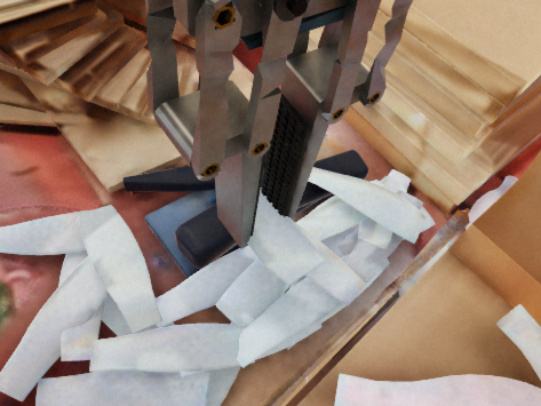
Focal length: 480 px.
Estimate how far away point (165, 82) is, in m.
0.149
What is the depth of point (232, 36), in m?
0.112
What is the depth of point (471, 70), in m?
0.307
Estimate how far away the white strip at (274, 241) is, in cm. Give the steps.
Actual span ≈ 2.6 cm
Opposite edges: (258, 258), (295, 221)
Span in pixels = √((295 - 258)² + (258 - 221)²) = 52 px
Depth = focal length × actual span / span in pixels = 480 × 2.6 / 52 = 24.0 cm
